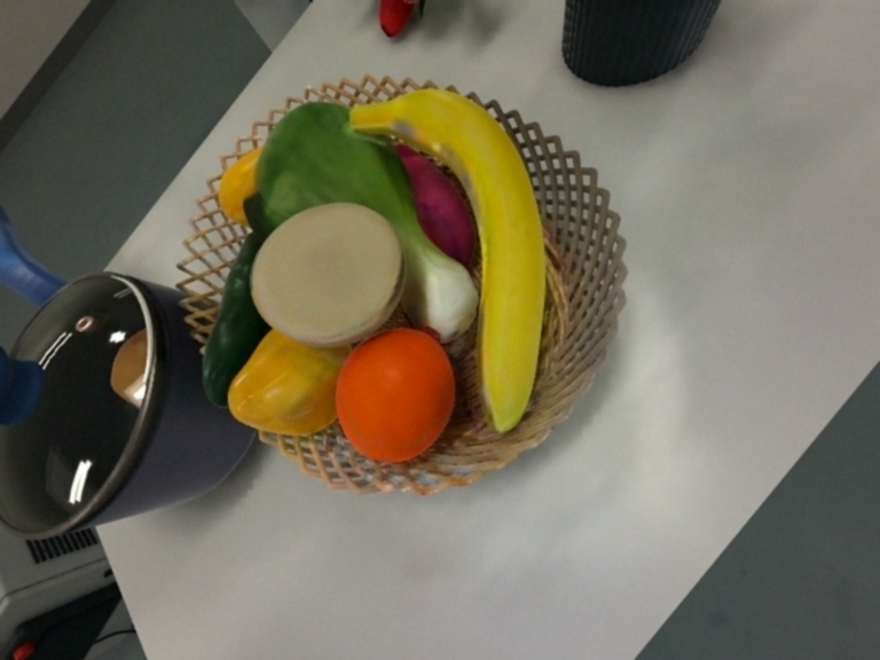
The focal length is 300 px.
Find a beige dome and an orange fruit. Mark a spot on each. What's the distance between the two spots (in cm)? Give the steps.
Beige dome: at (322, 248), depth ≈ 15.8 cm
Orange fruit: at (384, 419), depth ≈ 13.7 cm
Gap in the image plane ≈ 9.1 cm
Depth gap = 15.8 - 13.7 = 2.1 cm
Total distance = √(gap in the image plane² + depth gap²) = √(9.1² + 2.1²) = 9.3 cm
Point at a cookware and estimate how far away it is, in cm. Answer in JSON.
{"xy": [50, 432], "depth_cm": 17.6}
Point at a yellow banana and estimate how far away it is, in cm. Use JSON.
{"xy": [501, 183], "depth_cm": 15.6}
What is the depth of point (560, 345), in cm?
17.5
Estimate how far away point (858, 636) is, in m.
0.62
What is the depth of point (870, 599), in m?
0.63
